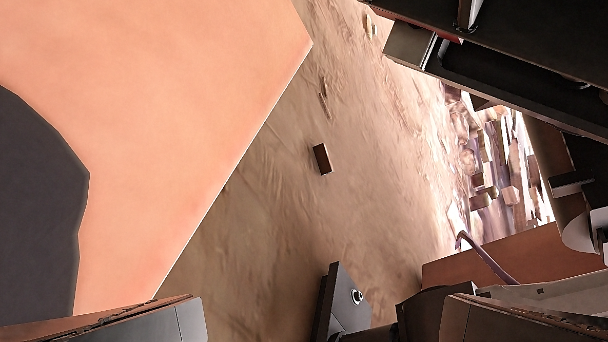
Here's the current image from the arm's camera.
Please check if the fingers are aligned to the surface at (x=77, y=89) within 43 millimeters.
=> nope
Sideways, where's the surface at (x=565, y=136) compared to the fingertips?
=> 93 millimeters right to line up with the surface at (x=565, y=136).
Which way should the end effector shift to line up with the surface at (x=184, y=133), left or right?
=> Left, judging by the image.
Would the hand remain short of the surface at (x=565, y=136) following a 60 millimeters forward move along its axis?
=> yep
